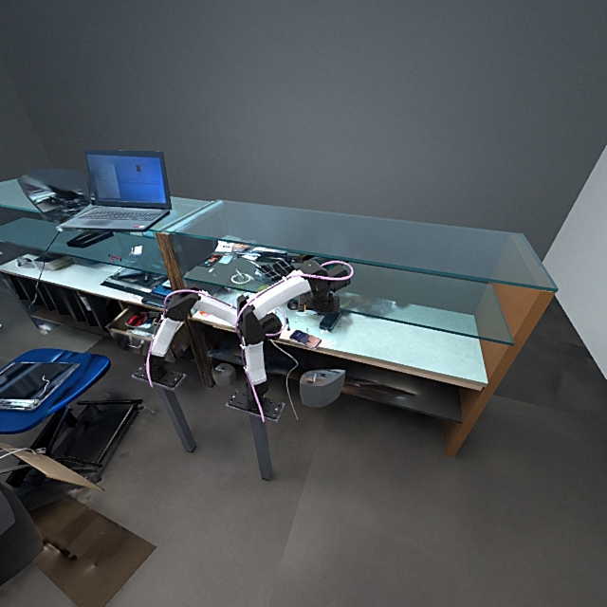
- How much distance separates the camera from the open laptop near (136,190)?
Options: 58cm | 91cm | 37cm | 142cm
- 142cm
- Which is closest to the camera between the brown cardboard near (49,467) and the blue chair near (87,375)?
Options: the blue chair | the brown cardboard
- the brown cardboard
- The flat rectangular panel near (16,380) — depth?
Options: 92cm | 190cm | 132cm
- 132cm
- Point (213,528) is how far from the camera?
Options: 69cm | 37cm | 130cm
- 130cm
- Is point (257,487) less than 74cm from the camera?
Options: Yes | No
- No
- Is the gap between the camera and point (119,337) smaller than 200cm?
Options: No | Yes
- Yes
